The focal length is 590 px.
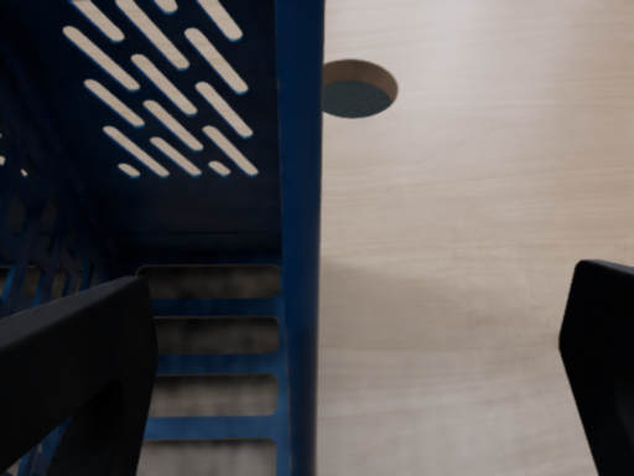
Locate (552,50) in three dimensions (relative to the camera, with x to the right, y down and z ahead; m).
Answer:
(0.135, -0.107, 0.335)

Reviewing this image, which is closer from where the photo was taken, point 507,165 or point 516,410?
point 516,410

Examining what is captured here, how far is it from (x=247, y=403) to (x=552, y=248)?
150mm

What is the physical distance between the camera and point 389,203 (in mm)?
274

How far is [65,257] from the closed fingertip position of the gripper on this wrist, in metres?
0.15

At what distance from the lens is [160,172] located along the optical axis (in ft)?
0.93

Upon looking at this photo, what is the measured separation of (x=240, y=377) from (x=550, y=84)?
0.23m

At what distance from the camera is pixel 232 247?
0.821 ft

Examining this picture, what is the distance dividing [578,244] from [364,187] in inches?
3.93

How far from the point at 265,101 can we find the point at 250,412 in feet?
0.38

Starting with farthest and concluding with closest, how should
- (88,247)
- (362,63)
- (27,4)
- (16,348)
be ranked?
(362,63) > (88,247) > (27,4) > (16,348)

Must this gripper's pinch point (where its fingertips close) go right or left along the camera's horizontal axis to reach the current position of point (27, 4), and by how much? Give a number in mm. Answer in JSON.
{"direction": "left", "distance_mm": 80}

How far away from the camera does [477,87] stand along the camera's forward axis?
1.041ft

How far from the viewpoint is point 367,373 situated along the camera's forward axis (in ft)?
0.75

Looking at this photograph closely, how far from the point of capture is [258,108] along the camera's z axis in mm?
184

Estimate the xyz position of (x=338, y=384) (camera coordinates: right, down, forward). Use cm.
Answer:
(0.8, 5.7, 22.7)

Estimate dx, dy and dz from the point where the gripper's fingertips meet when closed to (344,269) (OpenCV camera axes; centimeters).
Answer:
(0.7, 0.4, 17.4)

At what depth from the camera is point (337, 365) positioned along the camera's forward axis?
23.1 cm

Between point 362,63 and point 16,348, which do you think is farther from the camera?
point 362,63

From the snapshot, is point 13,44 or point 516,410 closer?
point 13,44

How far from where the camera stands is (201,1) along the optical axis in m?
0.35

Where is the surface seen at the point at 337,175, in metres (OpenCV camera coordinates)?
(0.010, -0.030, 0.283)

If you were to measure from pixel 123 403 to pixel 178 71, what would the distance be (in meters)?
0.12

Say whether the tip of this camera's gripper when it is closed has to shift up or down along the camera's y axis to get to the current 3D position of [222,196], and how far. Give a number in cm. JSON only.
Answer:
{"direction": "up", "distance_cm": 2.6}

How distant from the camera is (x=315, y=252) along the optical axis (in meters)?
0.04

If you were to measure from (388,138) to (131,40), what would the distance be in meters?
0.16

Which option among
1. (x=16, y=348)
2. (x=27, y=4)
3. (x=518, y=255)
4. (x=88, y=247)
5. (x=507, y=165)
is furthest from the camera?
(x=507, y=165)
